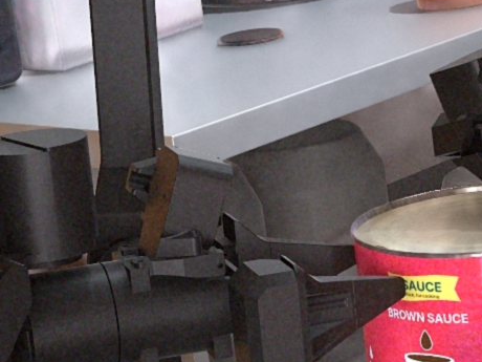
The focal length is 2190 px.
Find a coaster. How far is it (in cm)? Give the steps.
Pixel: (252, 38)
Endpoints: (217, 41), (283, 32)
Apparent span = √((283 - 217)² + (41 - 32)²) = 67 px
True span ≈ 7.6 cm
Depth = focal length · true span / apparent span = 2190 · 7.6 / 67 = 248.4 cm
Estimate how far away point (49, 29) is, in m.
2.422
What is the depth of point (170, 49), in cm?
248.6
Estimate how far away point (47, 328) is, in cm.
115.6
